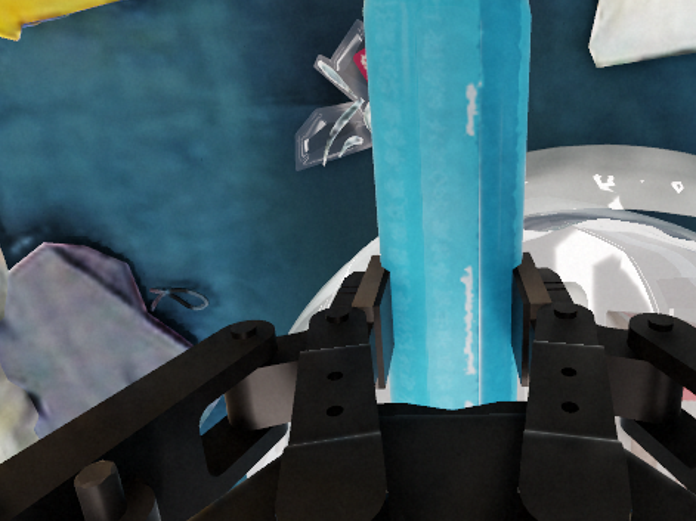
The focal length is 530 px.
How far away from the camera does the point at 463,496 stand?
0.07 metres

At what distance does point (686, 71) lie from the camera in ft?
0.85

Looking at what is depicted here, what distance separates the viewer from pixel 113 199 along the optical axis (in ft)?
1.15

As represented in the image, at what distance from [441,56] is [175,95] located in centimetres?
23.9

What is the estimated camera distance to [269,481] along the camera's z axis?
77mm

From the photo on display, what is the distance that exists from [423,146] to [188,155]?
23.6 centimetres

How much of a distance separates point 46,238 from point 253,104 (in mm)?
158

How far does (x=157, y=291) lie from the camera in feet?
1.20

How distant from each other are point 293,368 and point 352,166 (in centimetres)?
21.8

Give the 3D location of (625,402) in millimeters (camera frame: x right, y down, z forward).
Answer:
(58, 29, 101)

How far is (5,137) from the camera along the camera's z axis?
349 millimetres

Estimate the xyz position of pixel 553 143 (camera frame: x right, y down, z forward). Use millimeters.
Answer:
(122, -68, 289)

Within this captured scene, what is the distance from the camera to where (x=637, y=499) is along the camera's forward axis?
63 mm

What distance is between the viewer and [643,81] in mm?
267

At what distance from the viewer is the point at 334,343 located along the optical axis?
10.7 centimetres

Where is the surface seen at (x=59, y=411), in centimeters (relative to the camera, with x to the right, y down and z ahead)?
(-17.4, 9.4, 38.8)
